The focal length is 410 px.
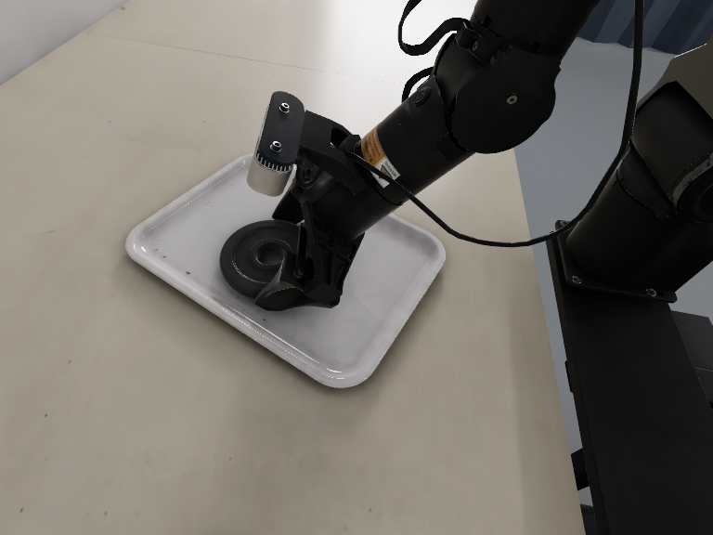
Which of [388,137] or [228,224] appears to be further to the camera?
[228,224]

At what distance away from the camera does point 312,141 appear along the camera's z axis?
27.2 cm

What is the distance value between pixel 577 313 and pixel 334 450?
0.23 m

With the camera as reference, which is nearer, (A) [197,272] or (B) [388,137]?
(B) [388,137]

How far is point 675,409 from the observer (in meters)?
0.30

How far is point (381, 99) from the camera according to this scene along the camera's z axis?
0.61m

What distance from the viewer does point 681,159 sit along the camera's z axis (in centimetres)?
26.2

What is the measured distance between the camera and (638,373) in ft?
1.04

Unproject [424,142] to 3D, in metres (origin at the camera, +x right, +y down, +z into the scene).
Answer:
(0.043, -0.079, 0.257)

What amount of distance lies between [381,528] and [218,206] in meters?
0.33

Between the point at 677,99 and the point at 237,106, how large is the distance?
49.1cm

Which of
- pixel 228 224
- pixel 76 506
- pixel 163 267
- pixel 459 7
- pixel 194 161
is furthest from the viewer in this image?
pixel 459 7

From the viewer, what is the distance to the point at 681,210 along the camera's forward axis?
26.9 centimetres

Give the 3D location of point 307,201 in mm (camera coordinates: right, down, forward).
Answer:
(-37, -51, 311)

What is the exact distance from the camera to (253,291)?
34.8cm

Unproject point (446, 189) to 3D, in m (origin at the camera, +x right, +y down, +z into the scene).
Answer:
(0.108, -0.094, 0.490)

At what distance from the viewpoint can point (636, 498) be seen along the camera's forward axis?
25.9 cm

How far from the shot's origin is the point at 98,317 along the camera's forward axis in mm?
339

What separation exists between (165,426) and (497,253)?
0.34 metres

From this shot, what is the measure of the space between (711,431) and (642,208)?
0.17 metres

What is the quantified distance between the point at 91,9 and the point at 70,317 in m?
0.61

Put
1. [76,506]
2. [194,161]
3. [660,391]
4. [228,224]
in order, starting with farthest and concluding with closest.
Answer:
[194,161] → [228,224] → [660,391] → [76,506]

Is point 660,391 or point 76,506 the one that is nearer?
point 76,506
